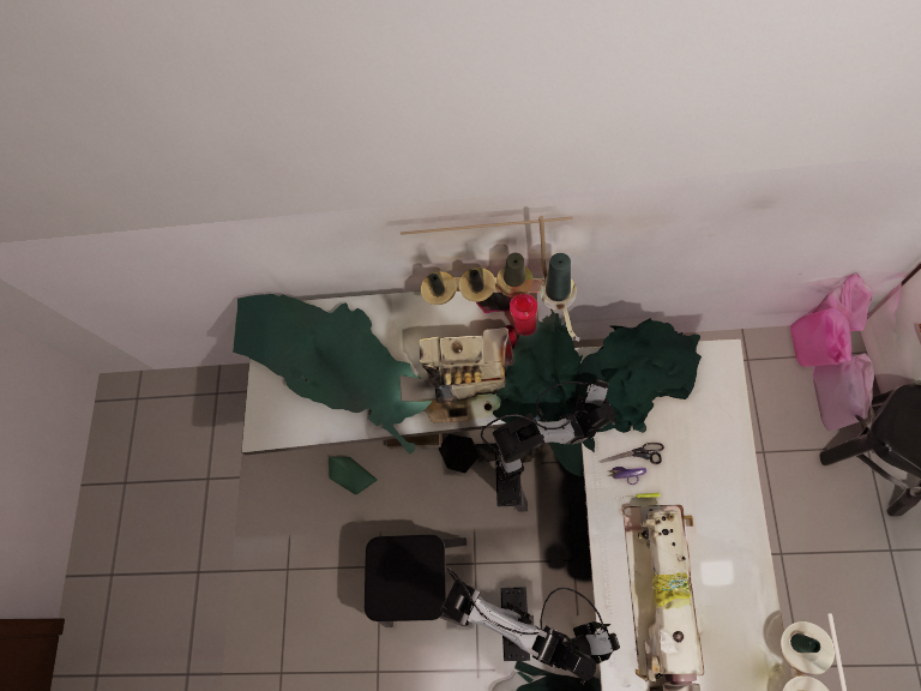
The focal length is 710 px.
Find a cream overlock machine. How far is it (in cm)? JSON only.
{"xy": [474, 364], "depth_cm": 230.5}
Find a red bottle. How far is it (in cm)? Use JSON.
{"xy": [528, 326], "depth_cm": 241.1}
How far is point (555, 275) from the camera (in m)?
2.24
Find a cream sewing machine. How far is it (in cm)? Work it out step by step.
Position in the image: (657, 559)
Edge pixels: (656, 505), (670, 683)
Span in the image = sqrt((670 - 656)^2 + (683 - 505)^2) = 179 px
True span: about 46.8 cm
Distance = focal length * true span / span in the image = 710 * 46.8 / 179 = 185.6 cm
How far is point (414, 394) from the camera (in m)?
2.45
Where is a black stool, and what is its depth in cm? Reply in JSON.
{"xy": [902, 414], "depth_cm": 258.9}
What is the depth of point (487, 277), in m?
2.44
